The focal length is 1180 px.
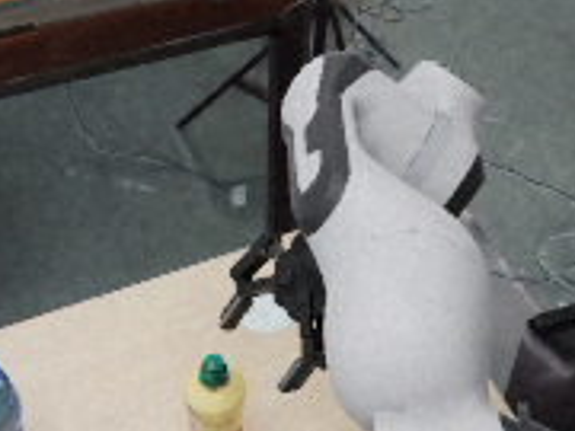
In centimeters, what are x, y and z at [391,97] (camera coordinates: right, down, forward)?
(8.7, -9.8, 97.7)

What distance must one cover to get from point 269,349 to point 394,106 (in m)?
0.516

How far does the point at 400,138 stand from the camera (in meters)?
0.969

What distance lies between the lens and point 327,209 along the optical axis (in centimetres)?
81.8

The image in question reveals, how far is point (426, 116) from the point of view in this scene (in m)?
0.985

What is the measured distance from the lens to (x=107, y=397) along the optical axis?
1363 millimetres

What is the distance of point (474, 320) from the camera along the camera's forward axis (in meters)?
0.707

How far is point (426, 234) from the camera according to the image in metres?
0.760

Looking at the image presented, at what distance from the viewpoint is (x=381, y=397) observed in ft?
2.252

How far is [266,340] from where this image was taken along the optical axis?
4.662 feet

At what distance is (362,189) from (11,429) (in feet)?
1.776

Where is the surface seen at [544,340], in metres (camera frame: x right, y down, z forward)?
(0.417, 0.201, 1.907)

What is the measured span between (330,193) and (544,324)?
113.8 cm

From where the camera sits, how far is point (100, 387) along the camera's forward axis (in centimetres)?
137.1

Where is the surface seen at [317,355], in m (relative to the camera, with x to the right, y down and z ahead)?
(0.029, 0.132, 1.119)
